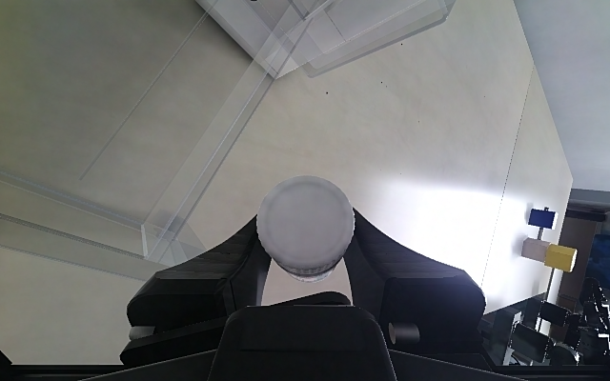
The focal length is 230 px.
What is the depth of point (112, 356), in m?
0.152
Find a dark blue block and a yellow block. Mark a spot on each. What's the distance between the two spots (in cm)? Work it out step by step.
Dark blue block: pixel (542, 220), depth ≈ 79.6 cm
Yellow block: pixel (559, 257), depth ≈ 74.9 cm
Offset in the image plane ≈ 11.6 cm
Depth offset = 79.6 - 74.9 = 4.7 cm
Total distance = √(offset in the image plane² + depth offset²) = √(11.6² + 4.7²) = 12.5 cm
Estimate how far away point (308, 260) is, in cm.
7.5
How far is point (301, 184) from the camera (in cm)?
8.8
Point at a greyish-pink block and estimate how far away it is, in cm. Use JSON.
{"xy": [530, 247], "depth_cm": 80.7}
